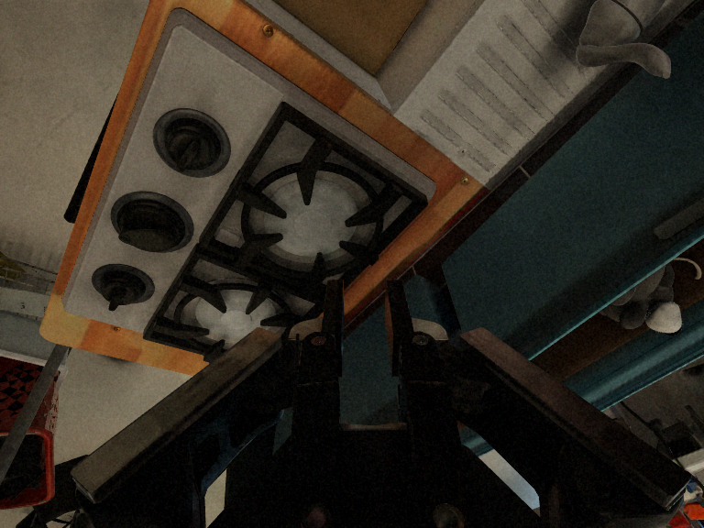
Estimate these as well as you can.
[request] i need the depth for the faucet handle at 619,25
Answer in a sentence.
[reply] The camera is 0.205 metres from the faucet handle at 619,25.
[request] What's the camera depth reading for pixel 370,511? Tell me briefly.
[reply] Roughly 0.080 metres from the viewpoint.
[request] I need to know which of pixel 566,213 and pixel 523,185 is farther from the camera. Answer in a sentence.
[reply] Pixel 523,185 is the farther one.
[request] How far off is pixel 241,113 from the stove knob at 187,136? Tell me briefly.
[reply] Somewhere around 0.038 metres.
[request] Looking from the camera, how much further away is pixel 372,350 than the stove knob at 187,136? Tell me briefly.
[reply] Just about 0.082 metres.
